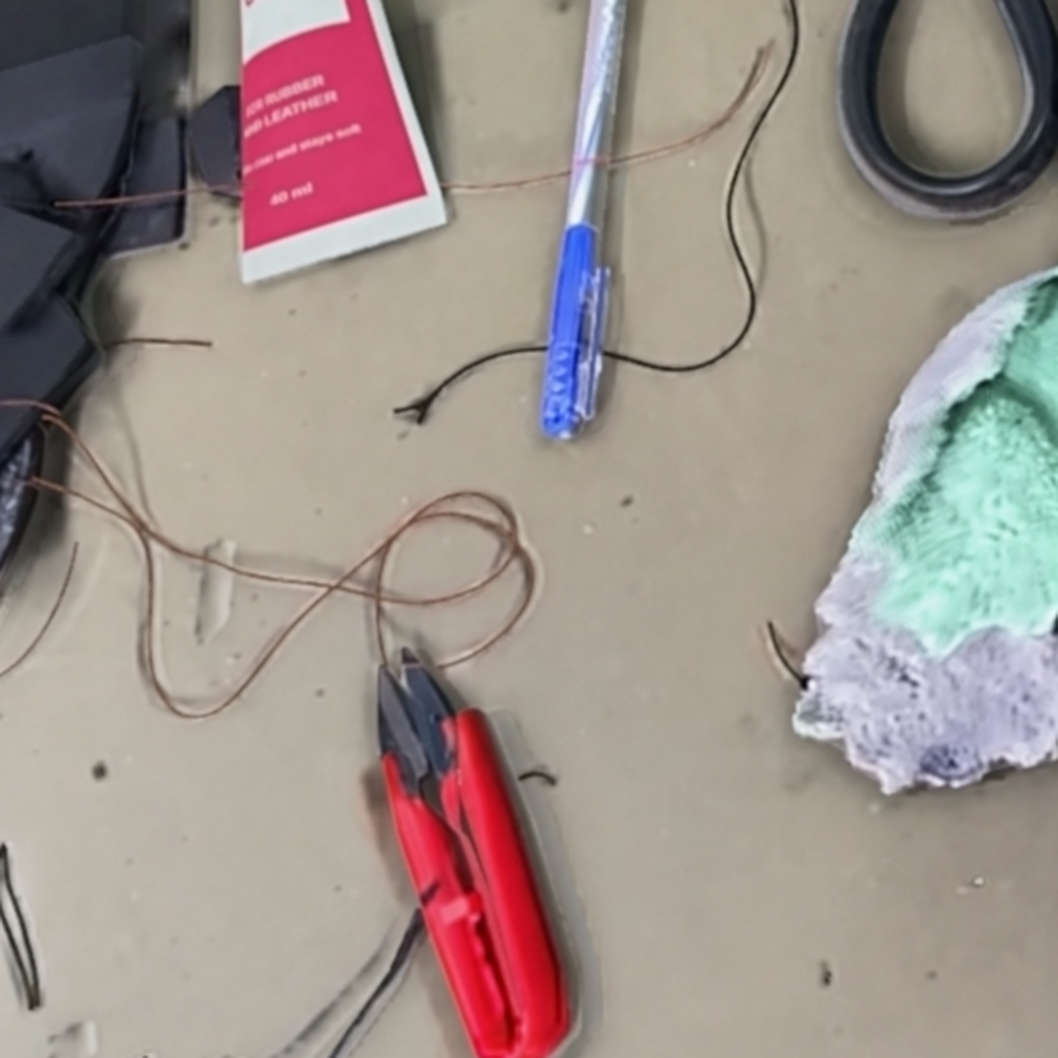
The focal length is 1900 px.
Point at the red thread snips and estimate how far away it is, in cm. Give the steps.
Position in the image: (505, 969)
Edges: (411, 876), (537, 835)
Size in the image = sqrt((537 - 411)**2 + (876 - 835)**2) = 133 px
Physical size ~ 3.2 cm
Depth = focal length * physical size / size in the image = 1900 * 3.2 / 133 = 45.7 cm
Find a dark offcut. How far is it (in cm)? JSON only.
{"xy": [48, 157], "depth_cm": 54.5}
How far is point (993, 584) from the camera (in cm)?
39.7
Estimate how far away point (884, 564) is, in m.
0.419
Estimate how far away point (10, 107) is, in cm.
55.5
